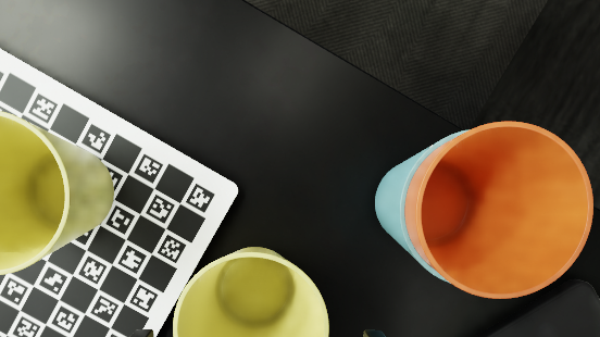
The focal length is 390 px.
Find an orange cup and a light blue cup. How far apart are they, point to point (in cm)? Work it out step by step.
Orange cup: pixel (485, 207), depth ≈ 23.3 cm
Light blue cup: pixel (395, 214), depth ≈ 20.0 cm
Offset in the image plane ≈ 6.6 cm
Depth offset = 23.3 − 20.0 = 3.3 cm
Distance = √(offset in the image plane² + depth offset²) = √(6.6² + 3.3²) = 7.4 cm
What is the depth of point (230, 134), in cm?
26.5
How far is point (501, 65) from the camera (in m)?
0.984
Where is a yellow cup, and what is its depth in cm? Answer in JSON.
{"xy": [242, 310], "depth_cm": 27.1}
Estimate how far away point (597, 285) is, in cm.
27.4
